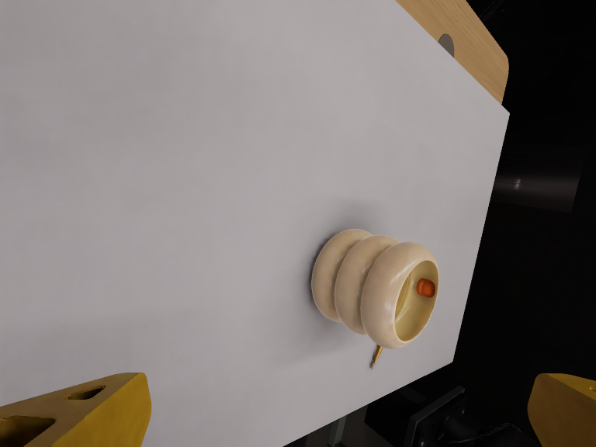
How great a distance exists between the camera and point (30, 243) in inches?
7.53

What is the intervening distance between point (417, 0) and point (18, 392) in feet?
1.758

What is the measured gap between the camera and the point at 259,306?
314 mm

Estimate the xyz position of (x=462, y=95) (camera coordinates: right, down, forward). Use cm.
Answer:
(24.5, -19.0, 50.2)

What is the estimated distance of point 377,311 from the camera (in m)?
0.287

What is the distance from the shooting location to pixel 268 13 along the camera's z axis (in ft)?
0.866

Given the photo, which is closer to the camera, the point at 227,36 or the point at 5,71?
the point at 5,71

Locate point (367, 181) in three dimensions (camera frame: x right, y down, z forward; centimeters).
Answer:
(8.0, -4.8, 38.7)

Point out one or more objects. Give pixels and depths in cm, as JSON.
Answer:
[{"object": "cream ribbed cup", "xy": [384, 304], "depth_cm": 28.4}]

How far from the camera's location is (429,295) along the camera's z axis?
350 millimetres

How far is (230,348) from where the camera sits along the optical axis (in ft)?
0.984

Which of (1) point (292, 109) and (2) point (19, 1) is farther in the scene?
(1) point (292, 109)

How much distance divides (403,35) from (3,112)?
14.79 inches

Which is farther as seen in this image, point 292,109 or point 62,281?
point 292,109

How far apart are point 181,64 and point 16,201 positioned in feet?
0.421

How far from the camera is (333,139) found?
33.7 centimetres

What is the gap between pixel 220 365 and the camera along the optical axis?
0.297m

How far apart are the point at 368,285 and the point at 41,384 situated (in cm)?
24.0
